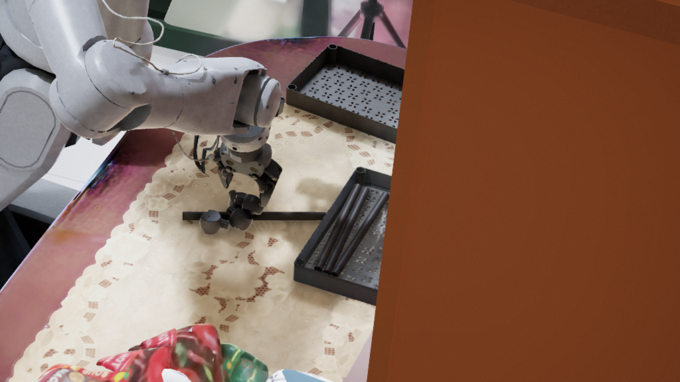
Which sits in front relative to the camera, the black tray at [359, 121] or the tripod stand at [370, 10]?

Going with the black tray.

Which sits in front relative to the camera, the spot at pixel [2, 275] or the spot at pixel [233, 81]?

Going with the spot at pixel [233, 81].

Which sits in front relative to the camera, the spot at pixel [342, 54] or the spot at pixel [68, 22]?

Going with the spot at pixel [68, 22].

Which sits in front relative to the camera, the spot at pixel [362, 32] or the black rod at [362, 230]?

Going with the black rod at [362, 230].

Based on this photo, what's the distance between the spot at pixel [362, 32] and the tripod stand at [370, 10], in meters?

About 0.05 m apart.

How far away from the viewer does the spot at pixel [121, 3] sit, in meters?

3.35 m from the camera.

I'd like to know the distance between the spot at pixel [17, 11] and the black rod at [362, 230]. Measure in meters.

Somewhere around 0.63 m.

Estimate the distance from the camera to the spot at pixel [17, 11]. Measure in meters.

Approximately 3.39 m.

